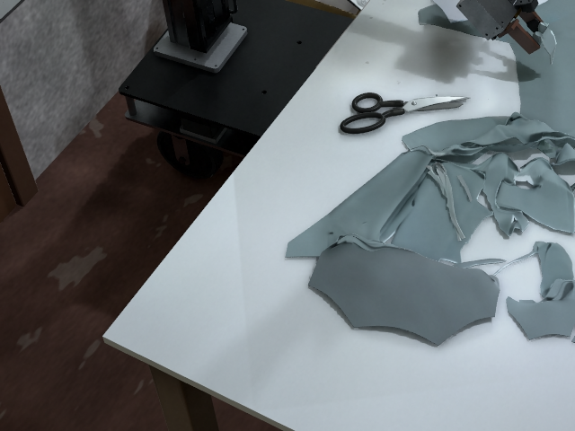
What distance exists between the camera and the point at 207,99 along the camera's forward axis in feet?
9.076

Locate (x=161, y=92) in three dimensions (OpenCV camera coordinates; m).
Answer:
(-0.313, -0.307, 2.794)

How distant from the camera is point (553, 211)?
6.006 feet

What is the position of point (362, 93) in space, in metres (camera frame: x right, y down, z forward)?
(0.135, -0.219, 2.029)

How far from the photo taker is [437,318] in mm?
1702

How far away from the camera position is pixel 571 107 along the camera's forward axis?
198.4 centimetres

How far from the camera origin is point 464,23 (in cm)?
214.3

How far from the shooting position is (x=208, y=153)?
117.21 inches

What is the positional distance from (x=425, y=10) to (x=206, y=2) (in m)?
0.801

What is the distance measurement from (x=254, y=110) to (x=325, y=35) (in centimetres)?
31.5

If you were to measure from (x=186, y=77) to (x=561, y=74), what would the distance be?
1086 millimetres

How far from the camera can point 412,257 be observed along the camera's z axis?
1758 mm

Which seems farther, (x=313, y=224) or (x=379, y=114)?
(x=379, y=114)

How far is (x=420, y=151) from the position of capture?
75.82 inches

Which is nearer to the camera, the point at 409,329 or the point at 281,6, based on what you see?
the point at 409,329

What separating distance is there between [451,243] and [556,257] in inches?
6.51

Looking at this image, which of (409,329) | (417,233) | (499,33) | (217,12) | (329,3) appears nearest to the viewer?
(409,329)

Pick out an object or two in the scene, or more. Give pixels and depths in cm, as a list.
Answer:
- narrow grey offcut [445,189]: 186.2 cm
- black handled scissors [418,101]: 200.8 cm
